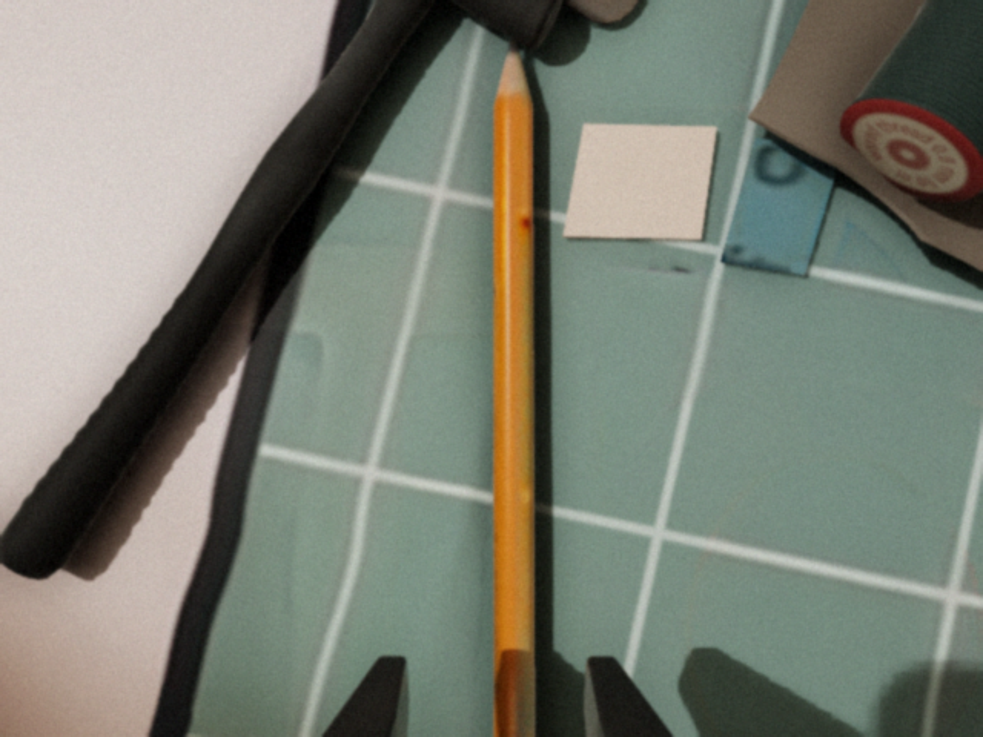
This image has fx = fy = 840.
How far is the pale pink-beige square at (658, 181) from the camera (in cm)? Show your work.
Actual size ≈ 2.6 cm
Edges: (572, 180), (709, 183)
Size in pixels = √((709 - 572)² + (183 - 180)²) = 137 px
Depth = focal length · actual size / size in pixels = 840 · 2.6 / 137 = 15.9 cm
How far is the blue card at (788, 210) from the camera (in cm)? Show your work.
Actual size ≈ 1.7 cm
Edges: (739, 197), (821, 220)
Size in pixels = √((821 - 739)² + (220 - 197)²) = 85 px
Depth = focal length · actual size / size in pixels = 840 · 1.7 / 85 = 16.8 cm
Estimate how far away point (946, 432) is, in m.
0.163
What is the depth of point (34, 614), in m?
0.159
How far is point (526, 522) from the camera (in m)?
0.153
